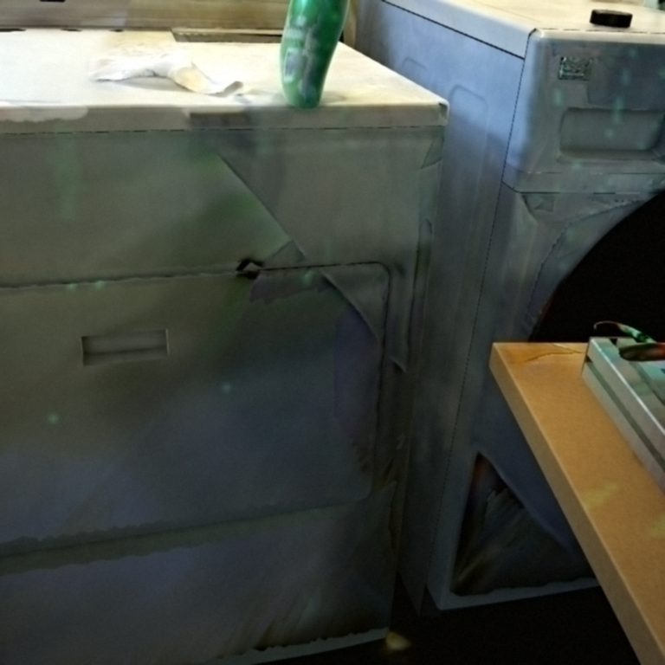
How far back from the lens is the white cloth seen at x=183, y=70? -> It's 89.1 cm away.
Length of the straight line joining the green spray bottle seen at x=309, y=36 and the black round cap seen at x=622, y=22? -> Approximately 42.4 cm.
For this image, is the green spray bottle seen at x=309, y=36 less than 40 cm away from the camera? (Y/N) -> N.
